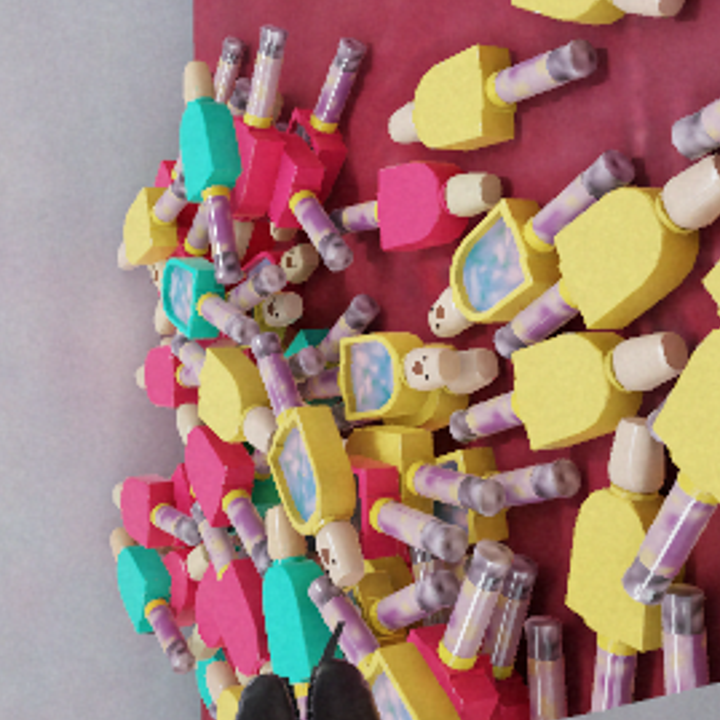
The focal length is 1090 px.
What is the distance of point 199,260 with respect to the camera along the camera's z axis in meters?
0.89

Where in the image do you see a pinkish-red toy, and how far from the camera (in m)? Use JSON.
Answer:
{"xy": [410, 215], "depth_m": 0.726}

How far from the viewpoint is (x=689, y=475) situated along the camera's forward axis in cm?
49.9

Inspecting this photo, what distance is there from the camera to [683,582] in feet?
1.89

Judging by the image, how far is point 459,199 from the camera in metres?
0.68

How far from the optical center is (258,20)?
97.5 cm

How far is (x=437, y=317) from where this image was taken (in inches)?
27.92

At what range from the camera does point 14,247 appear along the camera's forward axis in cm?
102.8
